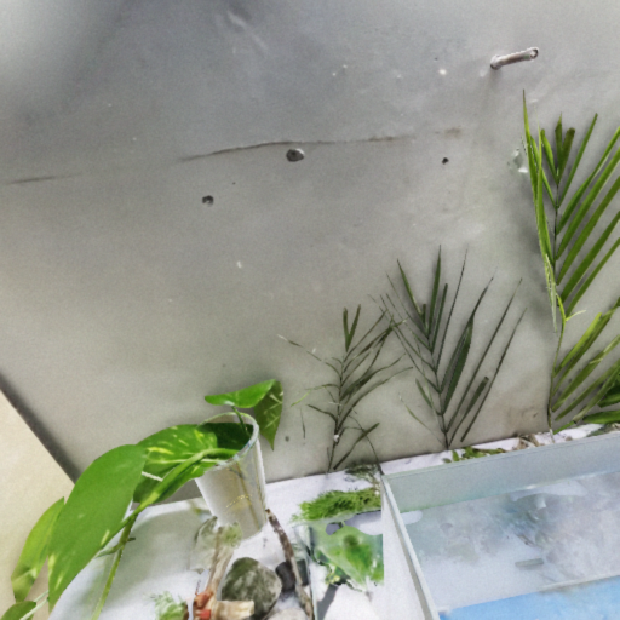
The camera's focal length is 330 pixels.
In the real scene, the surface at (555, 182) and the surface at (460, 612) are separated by 0.494m, point to point.
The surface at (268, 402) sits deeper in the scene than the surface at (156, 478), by 0.085m.
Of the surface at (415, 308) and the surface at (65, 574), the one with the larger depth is the surface at (415, 308).
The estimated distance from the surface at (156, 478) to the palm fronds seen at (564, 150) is 0.597m.
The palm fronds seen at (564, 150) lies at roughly 0.386m from the camera.
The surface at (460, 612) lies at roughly 0.358m from the camera.
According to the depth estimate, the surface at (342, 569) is 0.398m from the camera.
